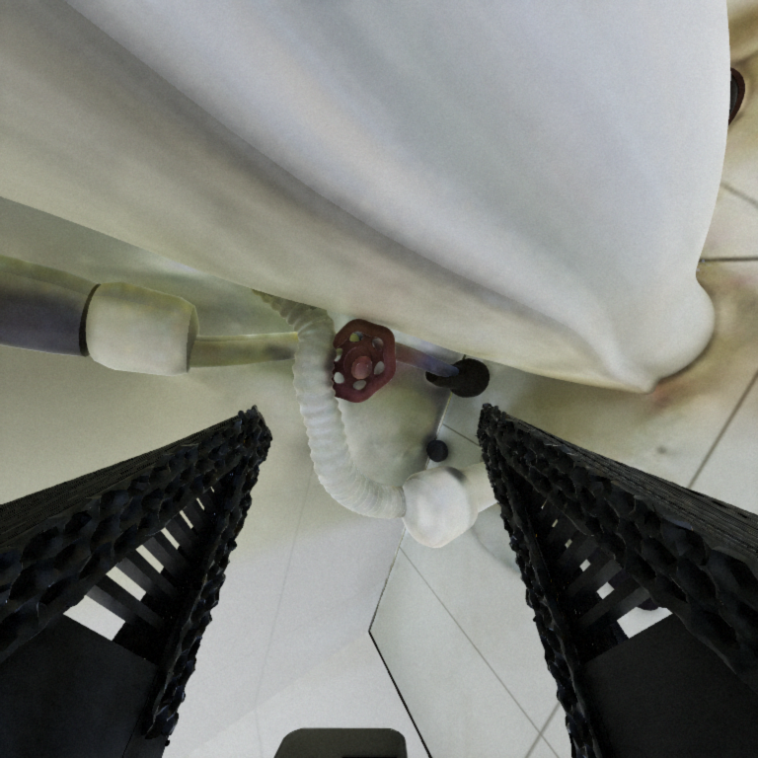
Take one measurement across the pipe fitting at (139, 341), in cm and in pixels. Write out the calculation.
Actual size ≈ 4.8 cm
Opposite edges: (133, 371), (151, 289)
Size in pixels = √((151 - 133)² + (371 - 289)²) = 84 px
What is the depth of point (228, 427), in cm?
7.0
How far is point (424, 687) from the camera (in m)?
0.461
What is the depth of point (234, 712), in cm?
40.9
